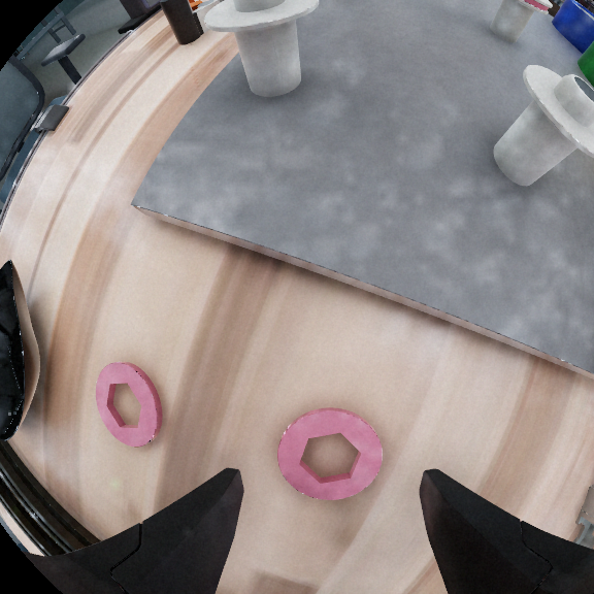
I need to know whether the grey rectangular board at (565, 220) is less than 200 millimeters from the hand's fingertips.
=> Yes
how much further does the gripper need to advance to be level with the gasket at (361, 475)
(Unit: millimeters) Digits only.
=> 15
If the gripper moves 8 millimeters in the direction it points, is it still short of pixel (134, 386), or not?
=> Yes
Before approaching the black shallow dish at (29, 371), how far must I move horizontally and vertically to be lined up, in millimeters?
=> 145 to the left and 20 up
Forward distance along the gripper's axis, fingertips to the black shallow dish at (29, 371), in millimeters? Digits only.
=> 6
